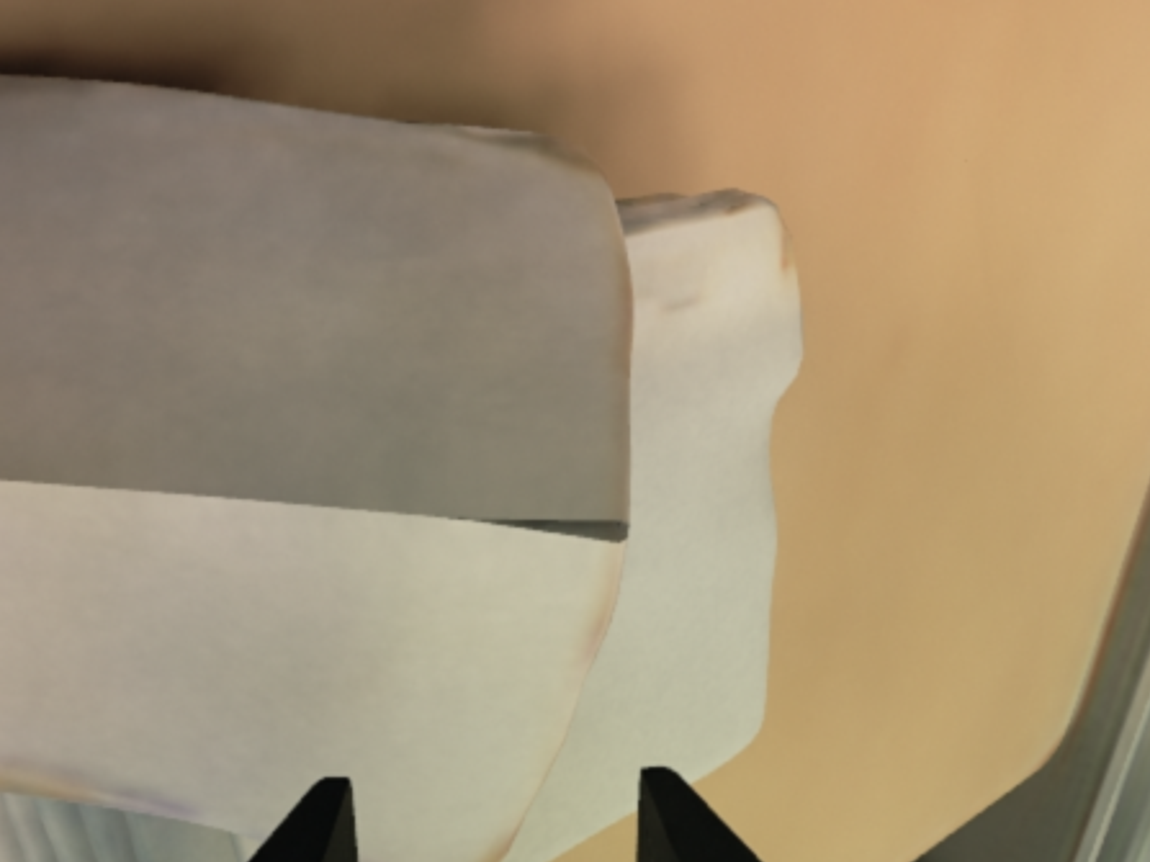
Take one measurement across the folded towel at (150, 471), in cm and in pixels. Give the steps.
Real span ≈ 12.7 cm
Opposite edges: (109, 807), (197, 90)
Span in the image = √((197 - 109)² + (807 - 90)²) = 722 px
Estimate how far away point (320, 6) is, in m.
0.238
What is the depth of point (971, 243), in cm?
42.6
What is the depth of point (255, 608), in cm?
17.7
